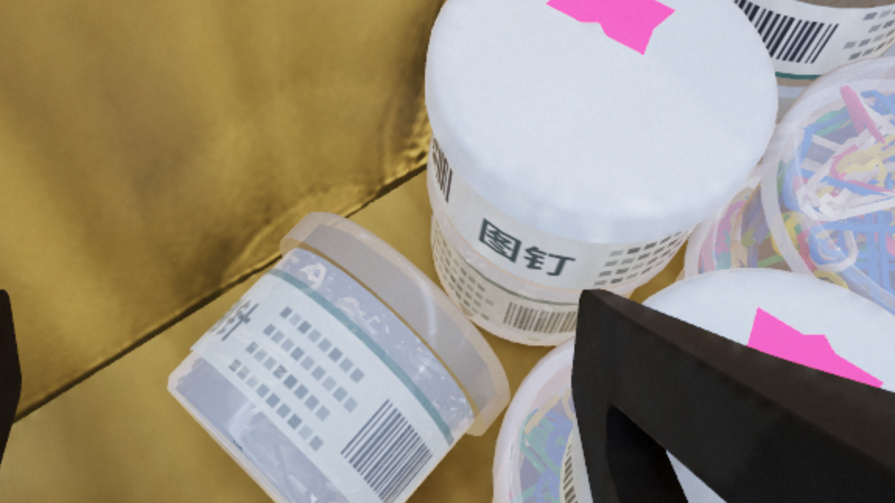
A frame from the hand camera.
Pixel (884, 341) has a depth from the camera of 0.137 meters.
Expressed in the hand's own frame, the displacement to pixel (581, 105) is 0.044 meters to the right, 0.012 meters up and 0.048 meters forward.
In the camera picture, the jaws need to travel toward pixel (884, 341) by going down.
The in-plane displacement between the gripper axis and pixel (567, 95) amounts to 0.042 meters to the right and 0.013 meters up.
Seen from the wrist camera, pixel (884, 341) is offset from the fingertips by 0.083 meters to the right.
